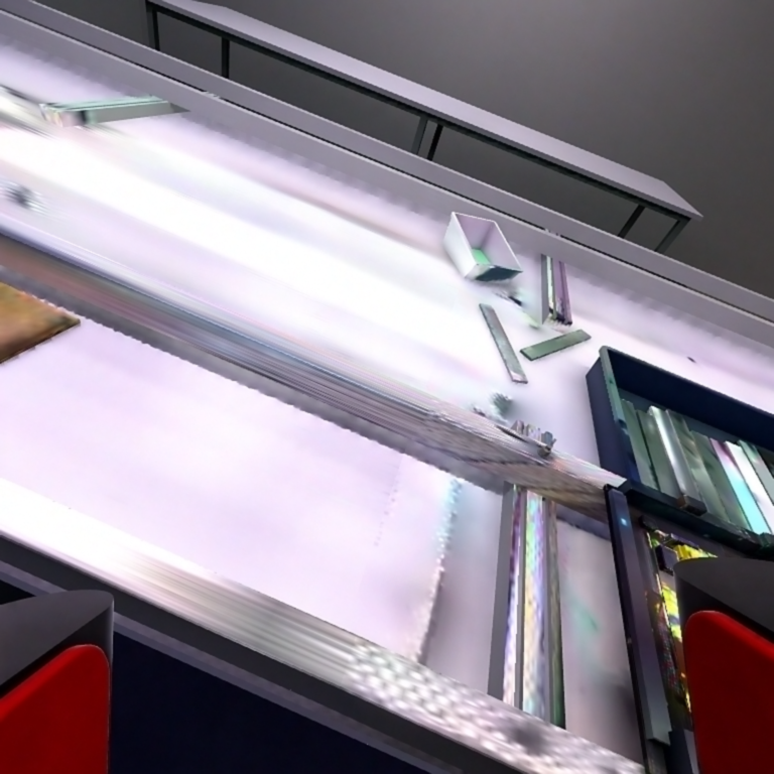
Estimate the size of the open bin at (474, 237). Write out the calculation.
Actual size ≈ 17.5 cm
Opposite edges: (455, 212), (501, 284)
Size in the image = √((501 − 455)² + (284 − 212)²) = 85 px
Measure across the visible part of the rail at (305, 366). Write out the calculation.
Actual size ≈ 4.8 cm
Opposite edges: (295, 390), (314, 345)
Size in the image = √((314 − 295)² + (390 − 345)²) = 49 px
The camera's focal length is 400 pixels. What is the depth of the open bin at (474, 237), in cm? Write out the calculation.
Distance from the camera = focal length × actual size / size in the image = 400 × 17.5 / 85 = 82.4 cm
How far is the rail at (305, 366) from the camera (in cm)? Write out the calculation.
Distance from the camera = focal length × actual size / size in the image = 400 × 4.8 / 49 = 39.2 cm
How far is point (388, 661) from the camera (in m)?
0.22
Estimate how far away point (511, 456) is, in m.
0.37
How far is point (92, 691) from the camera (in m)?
0.06
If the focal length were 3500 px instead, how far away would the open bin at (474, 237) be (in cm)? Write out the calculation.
Distance from the camera = focal length × actual size / size in the image = 3500 × 17.5 / 85 = 720.6 cm
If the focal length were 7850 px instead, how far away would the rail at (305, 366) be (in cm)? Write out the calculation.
Distance from the camera = focal length × actual size / size in the image = 7850 × 4.8 / 49 = 769.0 cm
